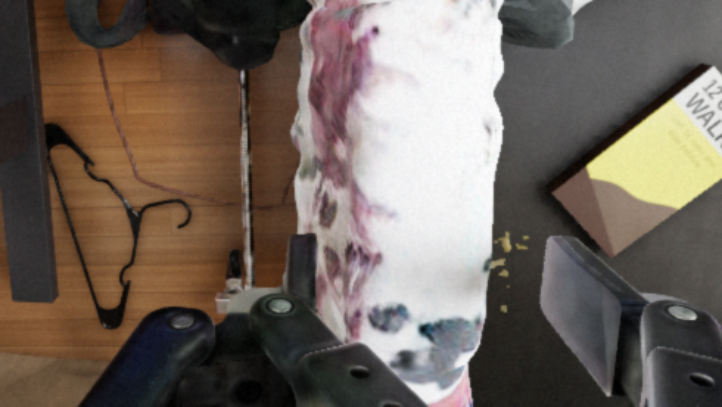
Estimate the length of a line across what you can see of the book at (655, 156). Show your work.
Physical size ~ 9.3 cm
Edges: (627, 121), (689, 200)
Size in the image = sqrt((689 - 627)**2 + (200 - 121)**2) = 100 px
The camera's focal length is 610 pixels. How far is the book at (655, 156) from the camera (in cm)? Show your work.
Depth = focal length * physical size / size in the image = 610 * 9.3 / 100 = 56.7 cm
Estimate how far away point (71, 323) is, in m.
1.173
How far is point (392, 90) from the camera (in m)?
0.152
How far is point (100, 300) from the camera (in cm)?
115.7
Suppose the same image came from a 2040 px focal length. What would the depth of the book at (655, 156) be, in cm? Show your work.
Depth = focal length * physical size / size in the image = 2040 * 9.3 / 100 = 189.7 cm
